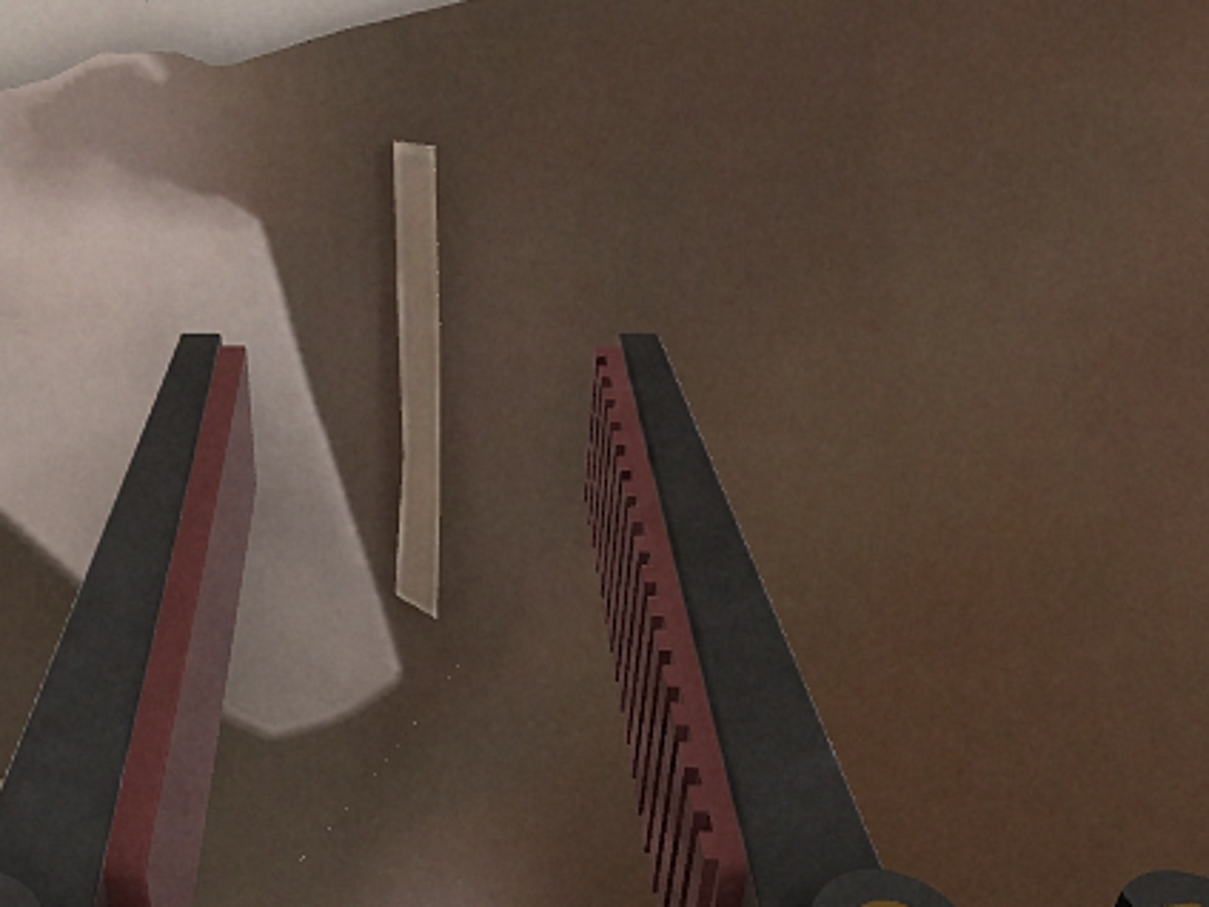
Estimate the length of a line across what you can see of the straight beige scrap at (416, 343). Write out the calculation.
Actual size ≈ 7.3 cm
Edge pixels: (415, 143), (419, 607)
Size in pixels = sqrt((419 - 415)^2 + (607 - 143)^2) = 464 px
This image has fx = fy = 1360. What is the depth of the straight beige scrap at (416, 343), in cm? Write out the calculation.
Distance from the camera = focal length * actual size / size in pixels = 1360 * 7.3 / 464 = 21.4 cm
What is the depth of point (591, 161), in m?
0.197
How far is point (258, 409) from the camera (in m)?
0.208
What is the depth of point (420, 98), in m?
0.195
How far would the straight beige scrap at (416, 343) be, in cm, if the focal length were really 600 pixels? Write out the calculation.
Distance from the camera = focal length * actual size / size in pixels = 600 * 7.3 / 464 = 9.4 cm
